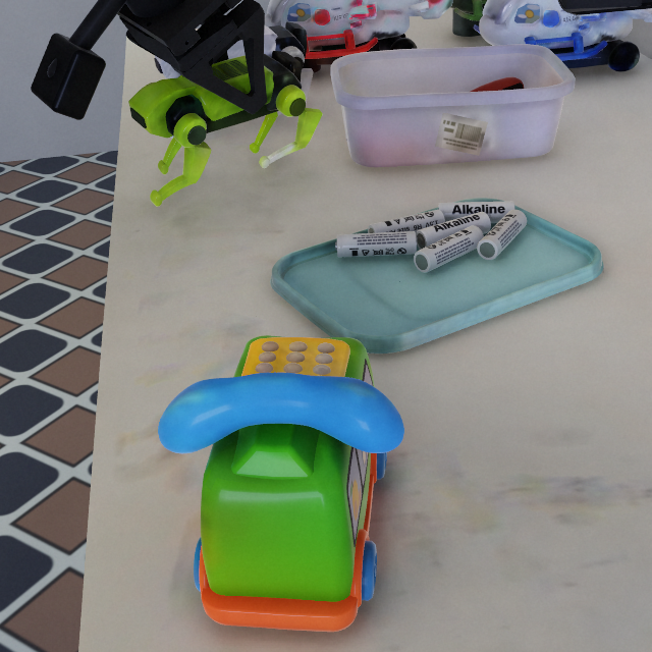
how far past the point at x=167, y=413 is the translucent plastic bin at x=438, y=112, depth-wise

14.9 inches.

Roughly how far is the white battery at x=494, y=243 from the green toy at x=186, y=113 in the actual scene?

9.0 inches.

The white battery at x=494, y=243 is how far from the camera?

23.5 inches.

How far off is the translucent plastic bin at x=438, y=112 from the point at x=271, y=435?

17.2 inches.

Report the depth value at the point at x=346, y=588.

13.9 inches.

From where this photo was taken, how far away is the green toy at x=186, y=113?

26.3 inches.

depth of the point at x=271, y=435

13.5 inches.

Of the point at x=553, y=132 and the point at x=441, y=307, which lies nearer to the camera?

The point at x=441, y=307.

